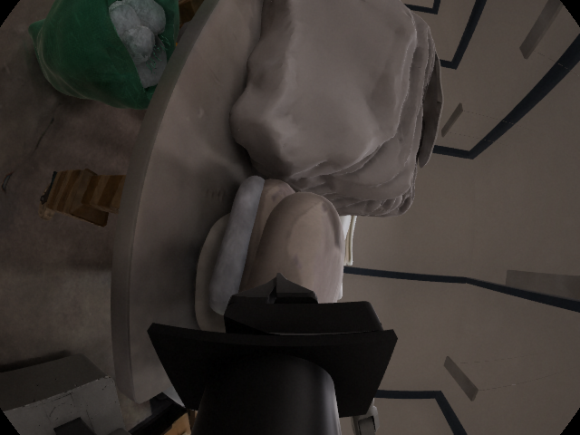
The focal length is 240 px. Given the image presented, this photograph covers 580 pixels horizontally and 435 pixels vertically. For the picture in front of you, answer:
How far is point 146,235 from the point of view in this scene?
20.6 cm

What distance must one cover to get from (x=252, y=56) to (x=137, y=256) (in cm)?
35.3

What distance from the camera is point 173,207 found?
0.243 meters

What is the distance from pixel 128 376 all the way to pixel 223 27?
0.458 meters

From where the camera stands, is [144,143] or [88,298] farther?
[88,298]

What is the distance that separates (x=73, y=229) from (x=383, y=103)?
3.395 ft

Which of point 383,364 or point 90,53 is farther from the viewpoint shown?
point 90,53

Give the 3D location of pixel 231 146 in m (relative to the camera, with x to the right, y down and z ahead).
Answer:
(-0.090, -0.110, 0.351)

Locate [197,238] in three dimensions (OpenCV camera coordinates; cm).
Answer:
(-12.0, 2.8, 29.3)

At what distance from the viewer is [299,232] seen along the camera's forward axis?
224 mm

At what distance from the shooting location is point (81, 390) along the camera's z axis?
15.69 inches

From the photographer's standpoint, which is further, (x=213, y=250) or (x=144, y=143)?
(x=213, y=250)

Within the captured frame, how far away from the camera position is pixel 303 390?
66mm

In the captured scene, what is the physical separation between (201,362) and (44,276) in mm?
933

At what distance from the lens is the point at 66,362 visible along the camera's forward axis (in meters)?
0.463

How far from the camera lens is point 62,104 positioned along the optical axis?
49.8 centimetres

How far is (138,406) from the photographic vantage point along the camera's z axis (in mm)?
853
